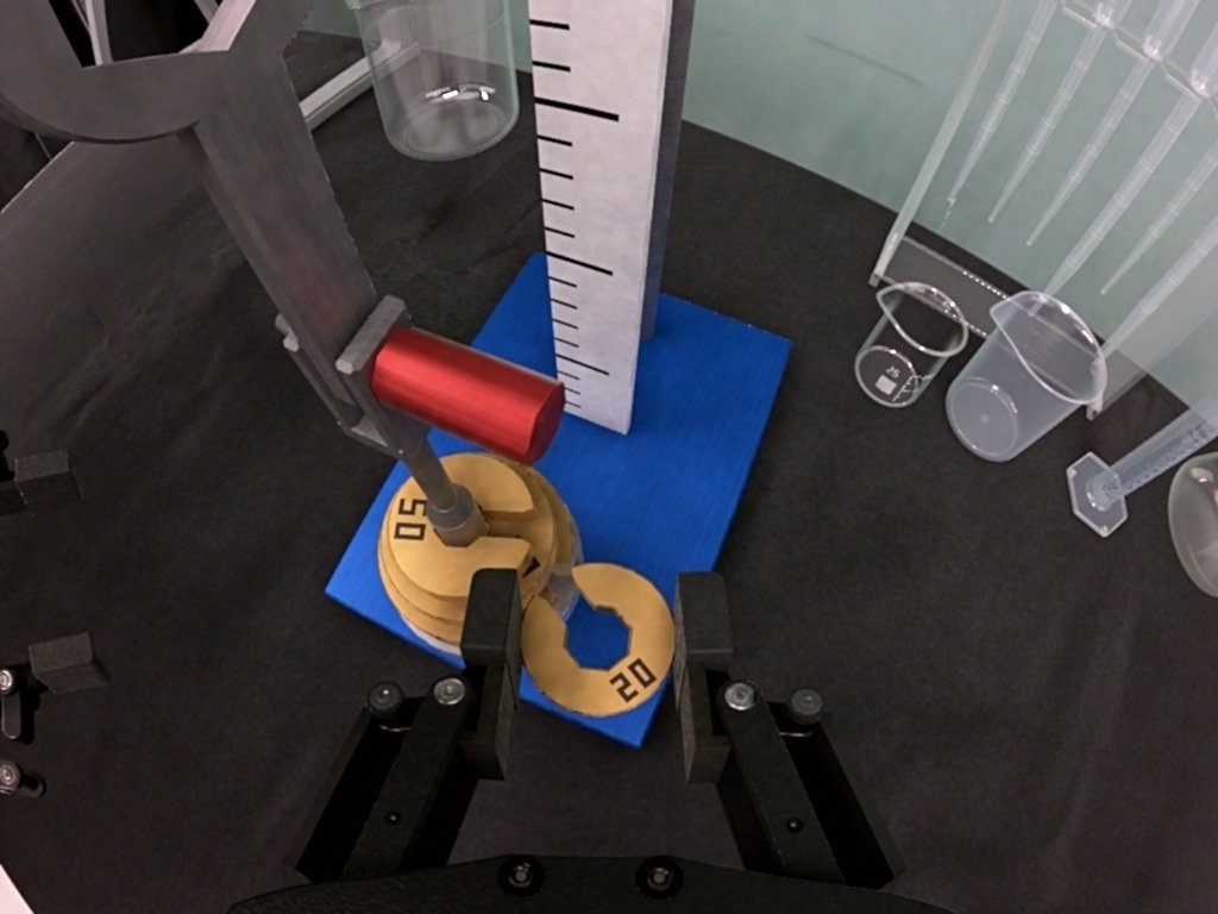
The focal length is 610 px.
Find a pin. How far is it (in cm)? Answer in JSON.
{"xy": [476, 412], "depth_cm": 6.8}
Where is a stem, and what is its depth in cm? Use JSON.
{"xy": [457, 530], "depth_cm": 12.7}
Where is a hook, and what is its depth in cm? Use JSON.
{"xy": [271, 198], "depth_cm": 4.7}
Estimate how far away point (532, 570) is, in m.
0.141
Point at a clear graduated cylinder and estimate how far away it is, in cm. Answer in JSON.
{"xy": [1090, 490], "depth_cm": 24.1}
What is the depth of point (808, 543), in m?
0.234
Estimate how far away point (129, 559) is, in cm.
22.1
